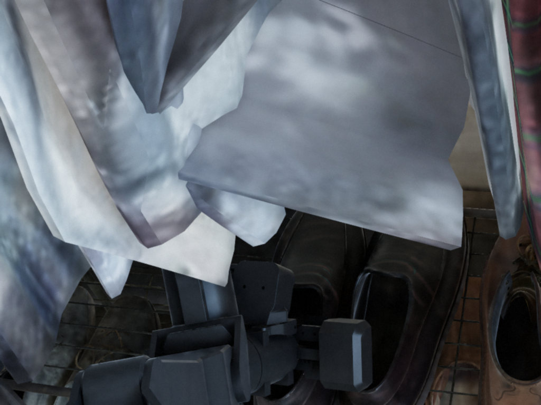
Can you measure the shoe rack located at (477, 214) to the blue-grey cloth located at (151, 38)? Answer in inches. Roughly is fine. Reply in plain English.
They're about 26 inches apart.
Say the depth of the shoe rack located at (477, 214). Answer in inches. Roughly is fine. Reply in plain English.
Depth: 44 inches.
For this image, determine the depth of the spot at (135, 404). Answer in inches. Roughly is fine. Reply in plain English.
I'd estimate 23 inches.
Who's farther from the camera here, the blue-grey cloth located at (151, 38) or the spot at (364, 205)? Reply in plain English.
The spot at (364, 205) is deeper.
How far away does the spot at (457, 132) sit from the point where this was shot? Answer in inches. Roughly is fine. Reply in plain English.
I'd estimate 30 inches.
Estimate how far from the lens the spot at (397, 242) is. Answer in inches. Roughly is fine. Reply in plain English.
Roughly 42 inches from the viewpoint.
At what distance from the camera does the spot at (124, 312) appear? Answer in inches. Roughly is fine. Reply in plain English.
The spot at (124, 312) sits about 53 inches away.
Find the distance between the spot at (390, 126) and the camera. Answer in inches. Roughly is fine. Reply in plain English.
Estimated at 29 inches.
